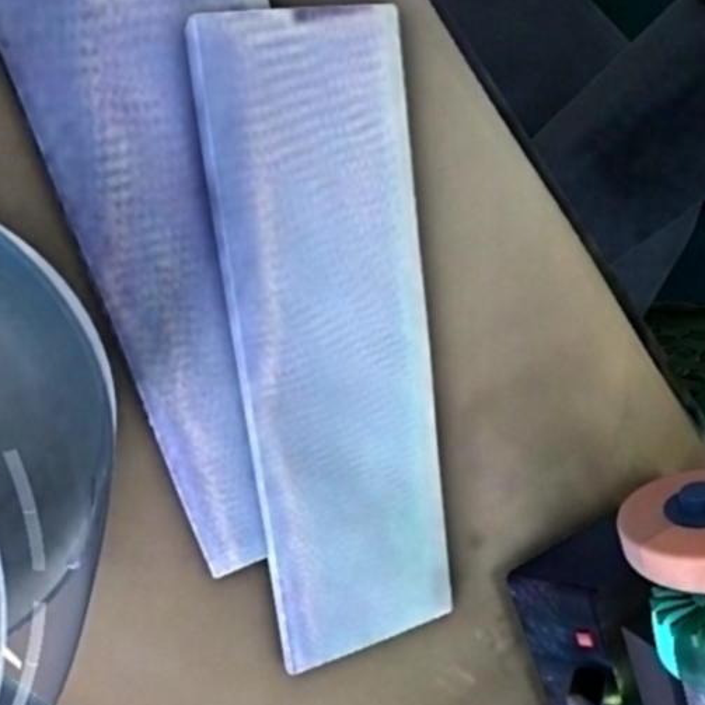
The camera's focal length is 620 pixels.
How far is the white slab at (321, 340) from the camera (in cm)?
28.9
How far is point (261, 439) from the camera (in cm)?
28.6
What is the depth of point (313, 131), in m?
0.263
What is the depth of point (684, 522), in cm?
27.8
